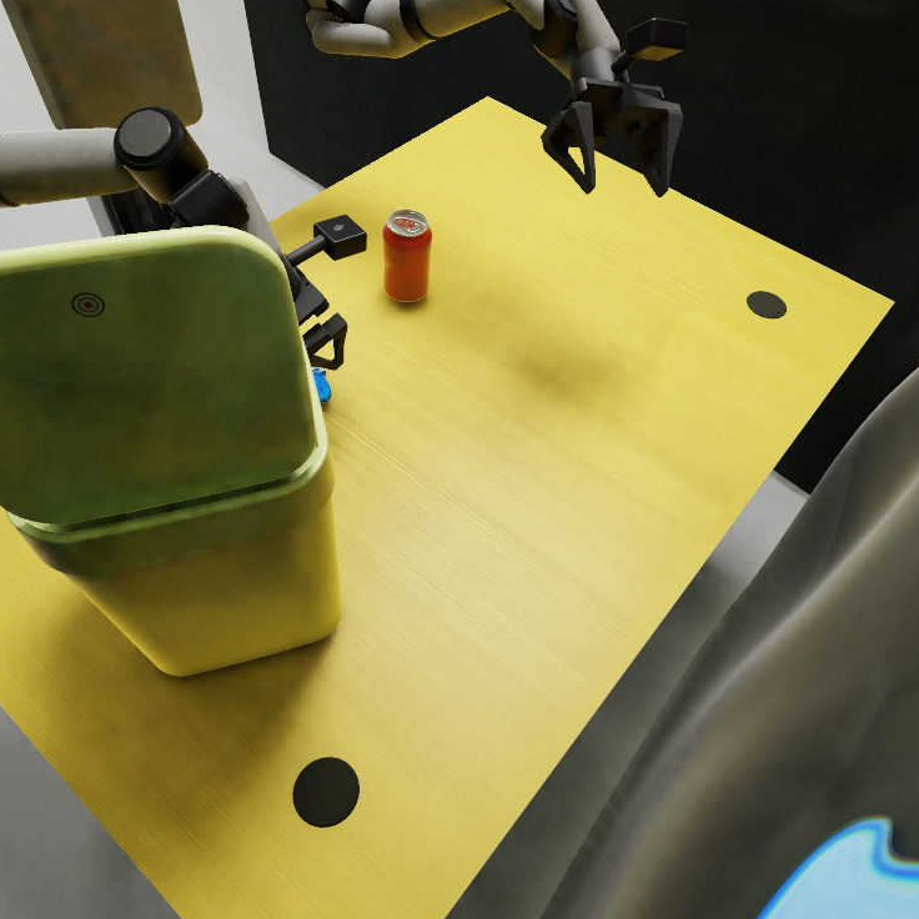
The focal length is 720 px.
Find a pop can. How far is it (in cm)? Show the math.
Pixel: (397, 237)
Endpoints: (407, 208), (407, 301)
Size in the image = 301 - 208 = 93 px
Real size ≈ 12.1 cm
Distance = focal length * real size / size in the image = 720 * 12.1 / 93 = 93.7 cm
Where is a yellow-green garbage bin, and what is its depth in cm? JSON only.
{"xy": [210, 398], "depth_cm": 41.6}
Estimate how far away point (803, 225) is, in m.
1.396
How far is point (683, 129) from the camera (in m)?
1.425
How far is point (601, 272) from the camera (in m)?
1.072
